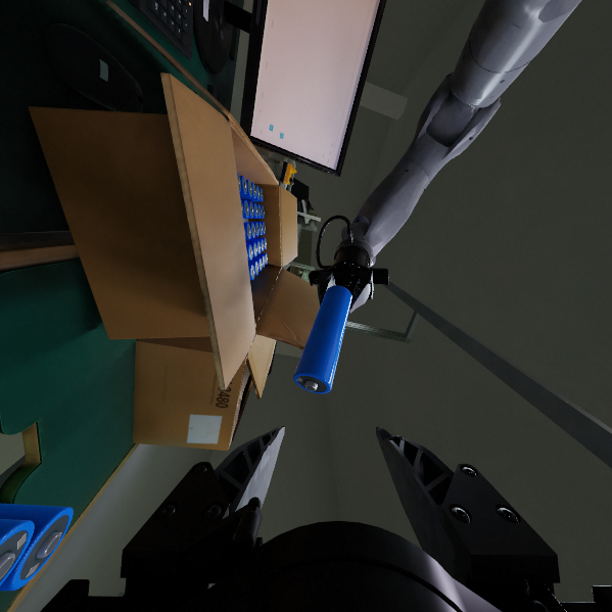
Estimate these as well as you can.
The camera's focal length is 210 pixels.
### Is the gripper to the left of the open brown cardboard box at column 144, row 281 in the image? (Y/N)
N

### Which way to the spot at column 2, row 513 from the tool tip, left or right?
The spot at column 2, row 513 is positioned to the gripper's left.

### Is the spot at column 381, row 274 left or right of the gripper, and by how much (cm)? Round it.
The left/right gap between the gripper fingers and the spot at column 381, row 274 measures 9 centimeters right.

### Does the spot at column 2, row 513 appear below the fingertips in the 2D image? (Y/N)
Y.

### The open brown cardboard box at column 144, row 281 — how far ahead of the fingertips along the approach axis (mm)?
Projected onto the approach axis, the distance from the fingertips to the open brown cardboard box at column 144, row 281 comes to 134 millimeters.

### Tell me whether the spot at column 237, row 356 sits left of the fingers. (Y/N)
Y

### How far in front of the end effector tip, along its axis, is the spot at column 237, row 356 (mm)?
Along where the gripper points, the separation between its tips and the spot at column 237, row 356 is 84 millimeters.

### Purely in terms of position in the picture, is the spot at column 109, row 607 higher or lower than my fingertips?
In the picture, the spot at column 109, row 607 appears lower than the fingertips.

